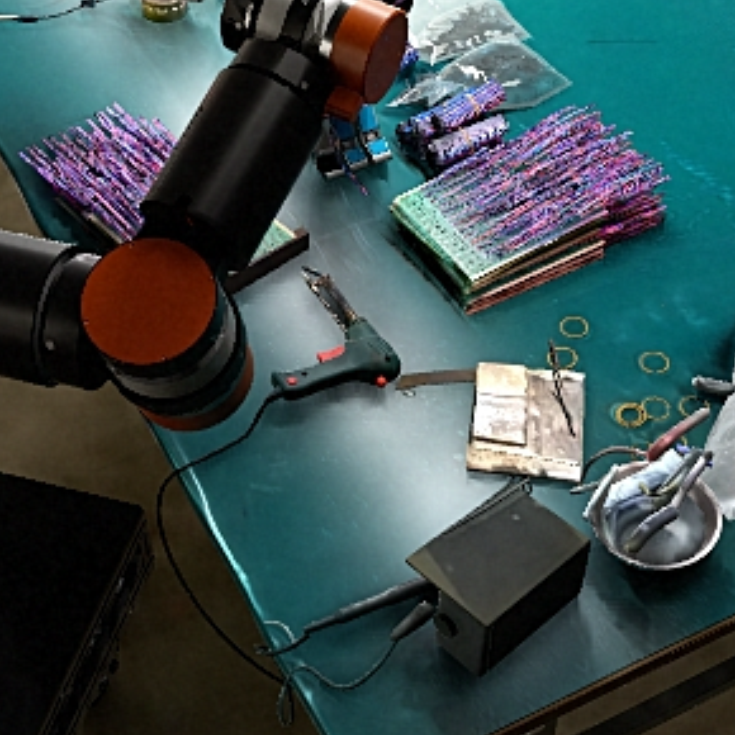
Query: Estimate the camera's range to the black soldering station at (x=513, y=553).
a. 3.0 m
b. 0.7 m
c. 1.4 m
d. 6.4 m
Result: c
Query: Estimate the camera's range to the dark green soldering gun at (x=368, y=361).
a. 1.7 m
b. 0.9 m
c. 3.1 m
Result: a
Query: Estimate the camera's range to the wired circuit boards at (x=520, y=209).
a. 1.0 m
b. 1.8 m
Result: b
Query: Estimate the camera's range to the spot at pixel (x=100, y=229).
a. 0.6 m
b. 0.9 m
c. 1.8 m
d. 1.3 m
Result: c
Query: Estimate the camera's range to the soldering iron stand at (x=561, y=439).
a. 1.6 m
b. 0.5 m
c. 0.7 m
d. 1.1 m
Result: a
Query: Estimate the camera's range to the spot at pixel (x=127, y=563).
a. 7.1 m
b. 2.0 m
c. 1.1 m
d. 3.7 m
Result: b
